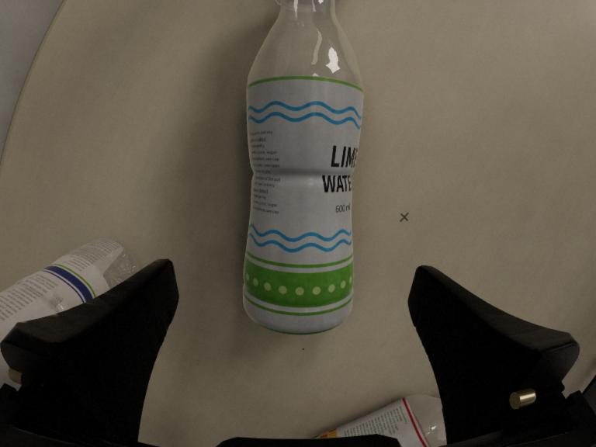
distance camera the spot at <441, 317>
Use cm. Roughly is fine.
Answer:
10 centimeters
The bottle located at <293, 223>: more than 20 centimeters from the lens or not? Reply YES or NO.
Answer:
NO
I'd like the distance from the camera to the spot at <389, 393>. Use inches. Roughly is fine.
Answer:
10 inches
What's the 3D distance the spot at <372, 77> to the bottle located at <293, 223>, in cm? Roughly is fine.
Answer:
13 centimeters
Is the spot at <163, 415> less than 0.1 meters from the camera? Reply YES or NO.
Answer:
NO
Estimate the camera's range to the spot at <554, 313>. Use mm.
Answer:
249 millimeters
